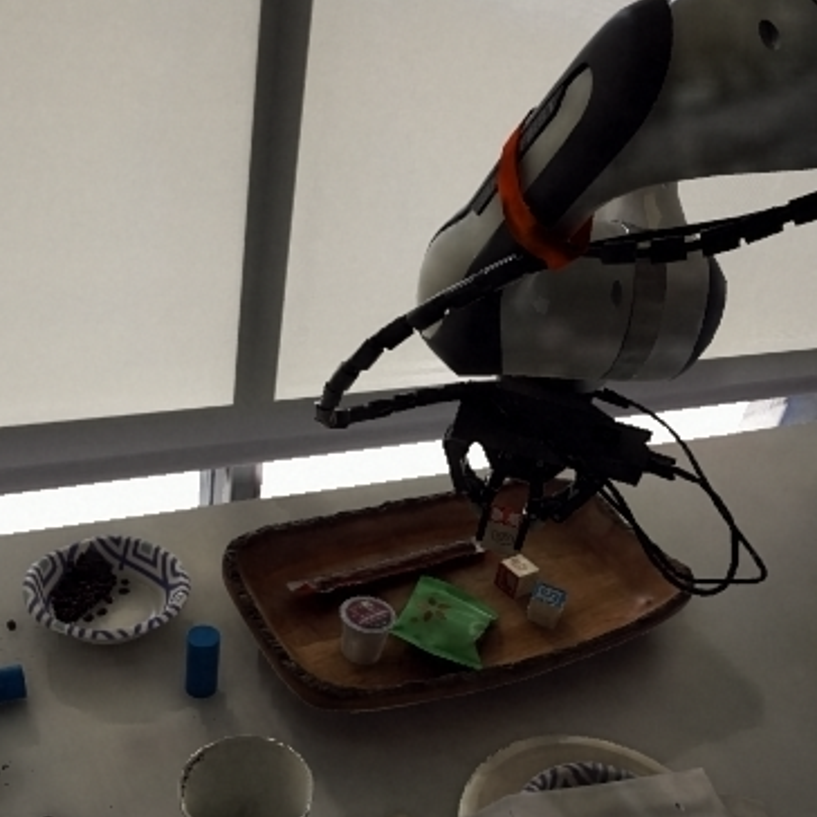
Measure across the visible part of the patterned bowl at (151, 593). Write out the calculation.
Real size: about 14.9 cm
Opposite edges: (23, 590), (190, 590)
Size in pixels = 190 - 23 = 167 px
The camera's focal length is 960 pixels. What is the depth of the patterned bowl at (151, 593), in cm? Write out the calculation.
Depth = focal length * real size / size in pixels = 960 * 14.9 / 167 = 85.7 cm
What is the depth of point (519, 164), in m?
0.48
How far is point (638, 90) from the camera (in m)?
0.39
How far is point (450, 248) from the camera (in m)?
0.55
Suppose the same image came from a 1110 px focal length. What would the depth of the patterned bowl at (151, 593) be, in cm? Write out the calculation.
Depth = focal length * real size / size in pixels = 1110 * 14.9 / 167 = 99.0 cm
